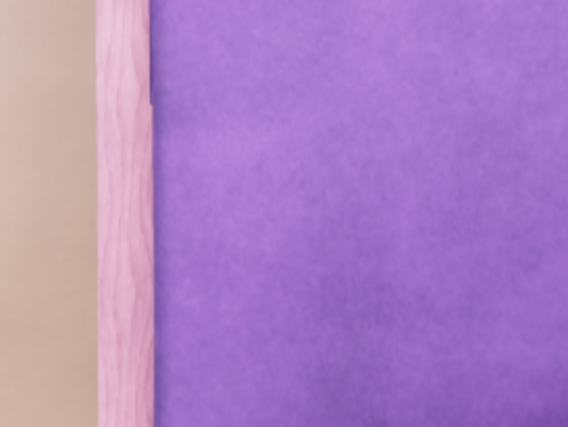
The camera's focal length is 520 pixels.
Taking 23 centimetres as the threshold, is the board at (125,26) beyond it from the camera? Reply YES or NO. NO
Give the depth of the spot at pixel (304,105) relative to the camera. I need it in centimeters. approx. 16.3 centimetres
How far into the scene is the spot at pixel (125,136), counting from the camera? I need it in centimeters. approx. 15.7 centimetres
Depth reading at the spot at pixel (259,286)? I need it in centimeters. approx. 16.8 centimetres
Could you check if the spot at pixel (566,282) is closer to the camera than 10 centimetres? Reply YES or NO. NO
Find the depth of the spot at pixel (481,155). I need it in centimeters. approx. 17.6 centimetres
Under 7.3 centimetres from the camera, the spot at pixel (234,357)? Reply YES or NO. NO
